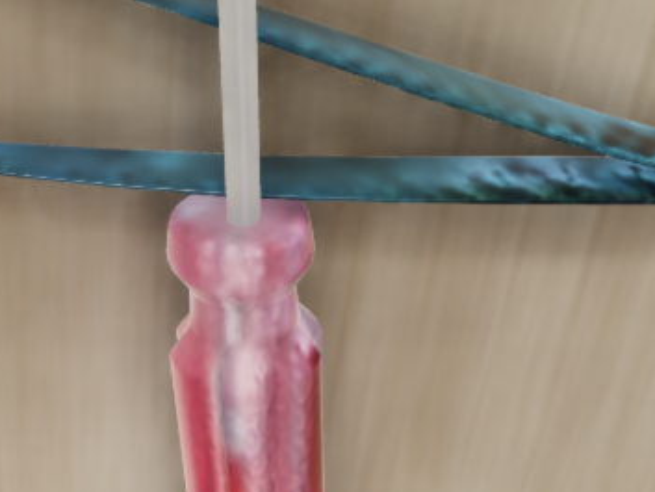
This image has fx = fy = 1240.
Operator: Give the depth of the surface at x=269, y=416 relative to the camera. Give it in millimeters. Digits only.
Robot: 122
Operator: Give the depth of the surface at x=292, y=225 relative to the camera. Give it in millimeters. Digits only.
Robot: 115
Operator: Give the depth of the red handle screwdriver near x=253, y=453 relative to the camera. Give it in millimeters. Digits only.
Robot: 124
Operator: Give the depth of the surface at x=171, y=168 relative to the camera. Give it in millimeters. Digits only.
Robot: 117
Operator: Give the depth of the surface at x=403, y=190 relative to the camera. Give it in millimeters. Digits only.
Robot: 118
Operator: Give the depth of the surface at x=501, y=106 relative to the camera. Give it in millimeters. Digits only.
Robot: 115
